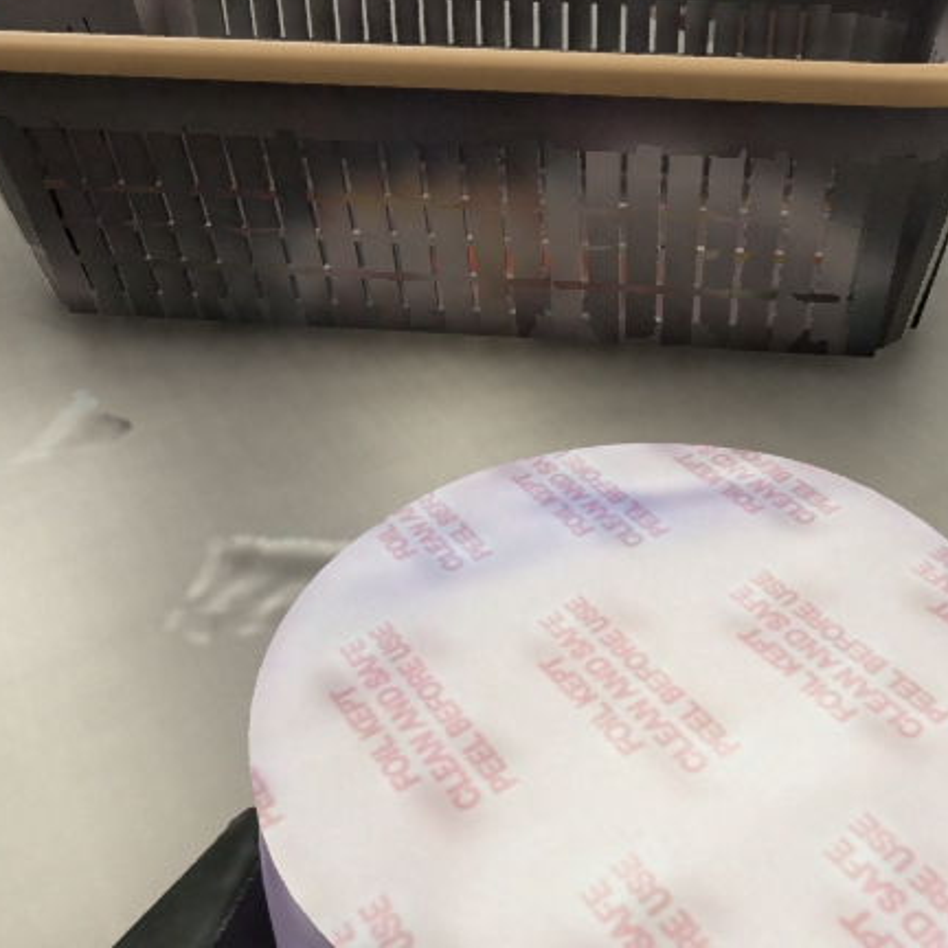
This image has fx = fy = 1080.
Q1. Quick sanity check: is the dark brown basket at pixel x=661, y=209 closer than 0.25 m to the end effector tips?
A1. yep

